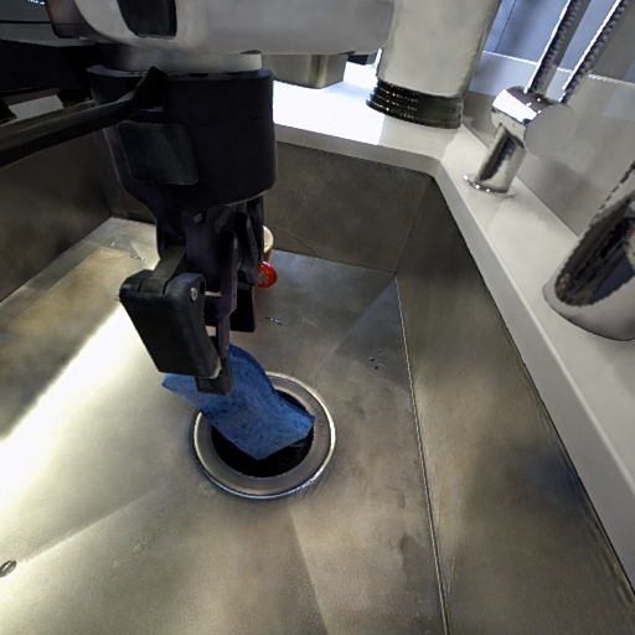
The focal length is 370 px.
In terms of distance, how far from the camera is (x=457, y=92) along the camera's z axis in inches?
21.69

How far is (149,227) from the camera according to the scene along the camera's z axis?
51.3 cm

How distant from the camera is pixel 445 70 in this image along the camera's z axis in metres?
0.524

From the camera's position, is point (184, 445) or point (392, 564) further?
point (184, 445)

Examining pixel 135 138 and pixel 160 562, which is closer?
pixel 135 138

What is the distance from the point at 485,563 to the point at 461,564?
2.7cm

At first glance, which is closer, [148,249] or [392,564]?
[392,564]

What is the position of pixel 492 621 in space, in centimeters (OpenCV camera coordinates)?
(8.7, 15.0, 18.0)

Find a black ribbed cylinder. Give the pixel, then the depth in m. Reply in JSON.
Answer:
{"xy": [433, 112], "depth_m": 0.558}

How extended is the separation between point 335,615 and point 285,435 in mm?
119

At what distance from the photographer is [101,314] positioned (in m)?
0.375

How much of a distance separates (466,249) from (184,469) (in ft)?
0.923

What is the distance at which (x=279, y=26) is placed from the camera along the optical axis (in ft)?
0.283

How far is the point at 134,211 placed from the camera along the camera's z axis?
50.7 centimetres

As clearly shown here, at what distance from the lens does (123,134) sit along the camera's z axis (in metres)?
0.135

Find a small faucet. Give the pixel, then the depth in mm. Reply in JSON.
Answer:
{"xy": [497, 177], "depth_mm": 349}

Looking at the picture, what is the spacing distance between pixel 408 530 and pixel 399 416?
9.9 centimetres

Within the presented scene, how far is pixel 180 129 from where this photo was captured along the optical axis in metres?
0.133

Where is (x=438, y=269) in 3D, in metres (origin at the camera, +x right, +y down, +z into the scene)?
(0.118, -0.047, 0.357)
